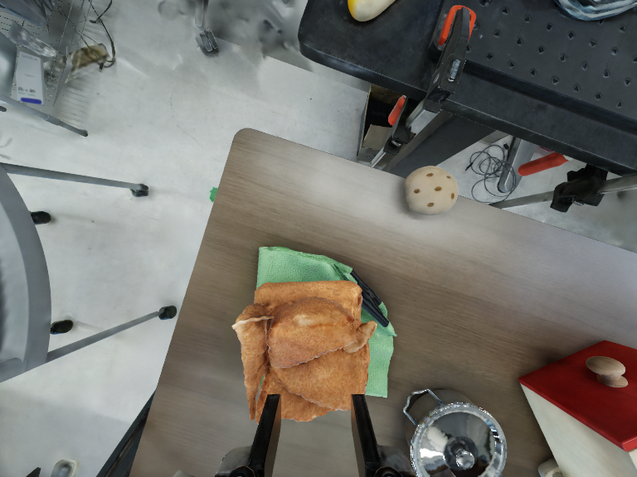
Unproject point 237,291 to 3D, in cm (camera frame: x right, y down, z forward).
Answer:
(-9.1, 6.0, 24.1)

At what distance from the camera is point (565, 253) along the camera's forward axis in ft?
0.820

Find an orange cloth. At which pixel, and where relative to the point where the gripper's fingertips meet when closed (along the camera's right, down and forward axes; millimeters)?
(332,358), offset (12, -1, 47)

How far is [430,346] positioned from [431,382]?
0.042 m

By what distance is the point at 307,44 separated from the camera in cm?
23.4

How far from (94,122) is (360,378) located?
1.391 meters

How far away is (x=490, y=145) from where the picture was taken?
3.178 feet

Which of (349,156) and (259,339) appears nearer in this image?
(259,339)

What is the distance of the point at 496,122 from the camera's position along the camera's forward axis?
245 millimetres

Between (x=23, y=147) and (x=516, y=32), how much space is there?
163.2cm

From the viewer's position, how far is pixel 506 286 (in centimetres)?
24.9

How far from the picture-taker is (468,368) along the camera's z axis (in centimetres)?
24.9

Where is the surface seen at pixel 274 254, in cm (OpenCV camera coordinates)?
(-4.6, 1.7, 22.5)

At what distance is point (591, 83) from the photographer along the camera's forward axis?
9.04 inches

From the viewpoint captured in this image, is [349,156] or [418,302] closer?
[418,302]

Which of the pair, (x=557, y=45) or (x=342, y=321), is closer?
(x=342, y=321)

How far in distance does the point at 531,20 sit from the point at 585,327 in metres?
0.351

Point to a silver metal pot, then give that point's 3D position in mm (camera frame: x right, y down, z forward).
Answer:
(430, 401), at (123, 179, 234)

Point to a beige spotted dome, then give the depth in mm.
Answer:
(437, 198), 215 mm

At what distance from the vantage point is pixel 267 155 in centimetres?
23.9
